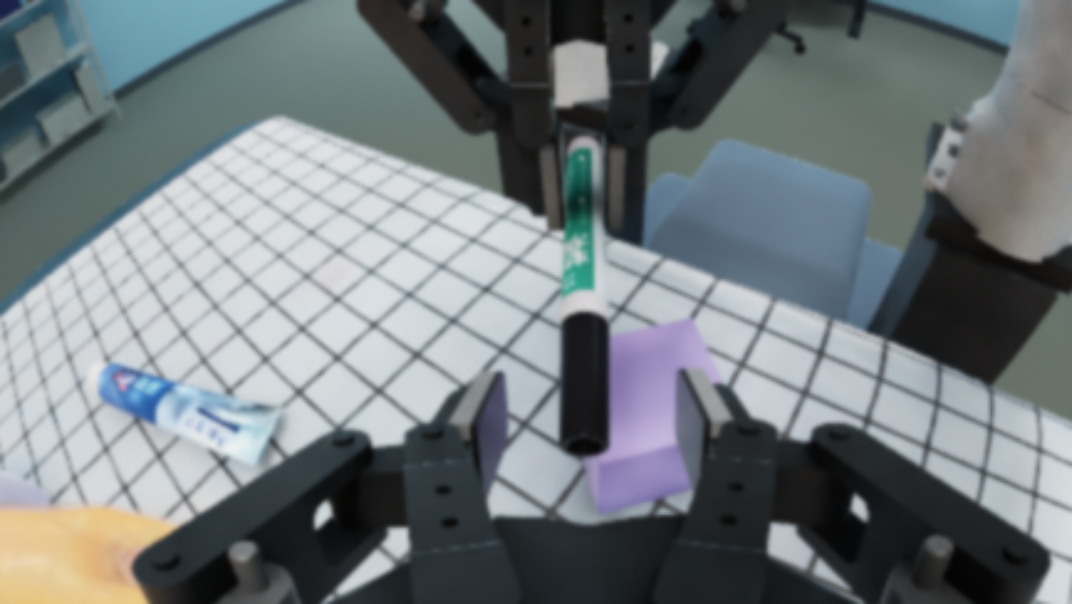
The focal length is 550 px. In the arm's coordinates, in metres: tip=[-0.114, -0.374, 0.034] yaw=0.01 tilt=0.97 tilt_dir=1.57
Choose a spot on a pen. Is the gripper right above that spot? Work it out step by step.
Pen: pixel (587, 268)
Spot straight below the gripper: (591, 415)
Error right in the image: about 0.000 m
Error up in the image: about 0.046 m
Image right, in the arm's axes = (cos(yaw), sin(yaw)) = (cos(0.01), sin(0.01)) = (1.000, 0.010)
Image up, in the arm's axes = (-sin(yaw), cos(yaw)) = (-0.010, 1.000)
Move = error right * image right + error up * image up = 0.000 * (1.000, 0.010) + 0.046 * (-0.010, 1.000) = (0.000, 0.046) m
New position = tip + move = (-0.114, -0.374) + (0.000, 0.046) = (-0.114, -0.328) m
Length of the move = sqrt(0.000^2 + 0.046^2) = 0.046 m
Lined up (within 0.02 m)? 0.046 >= 0.02, so no
